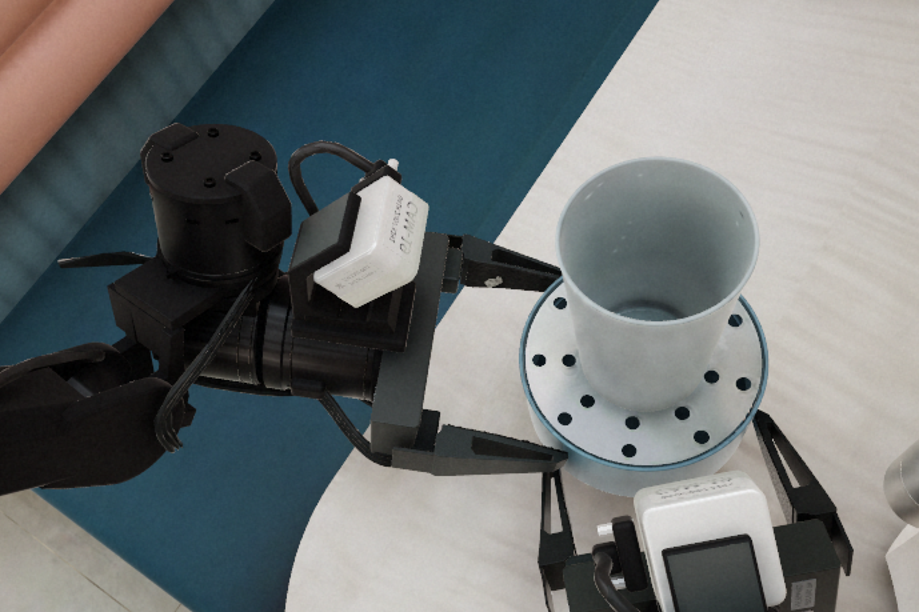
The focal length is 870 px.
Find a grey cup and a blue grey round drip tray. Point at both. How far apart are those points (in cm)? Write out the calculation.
Grey cup: at (664, 264), depth ≈ 40.1 cm
Blue grey round drip tray: at (576, 462), depth ≈ 42.1 cm
Offset in the image plane ≈ 10.1 cm
Depth offset = 42.1 − 40.1 = 2.0 cm
Total distance = √(offset in the image plane² + depth offset²) = √(10.1² + 2.0²) = 10.3 cm
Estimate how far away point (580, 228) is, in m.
0.361
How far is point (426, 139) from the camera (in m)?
1.021
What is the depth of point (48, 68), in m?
0.882
